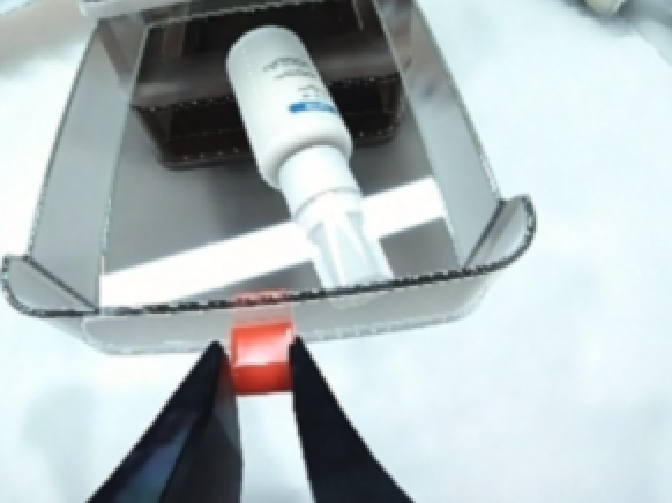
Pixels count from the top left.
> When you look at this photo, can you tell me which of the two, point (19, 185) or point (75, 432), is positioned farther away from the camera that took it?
Point (19, 185)
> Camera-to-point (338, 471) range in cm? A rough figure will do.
Around 7 centimetres
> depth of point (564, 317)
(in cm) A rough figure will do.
Around 19 centimetres
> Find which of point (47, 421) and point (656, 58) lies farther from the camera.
Point (656, 58)
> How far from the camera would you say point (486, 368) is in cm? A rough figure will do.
Around 18 centimetres
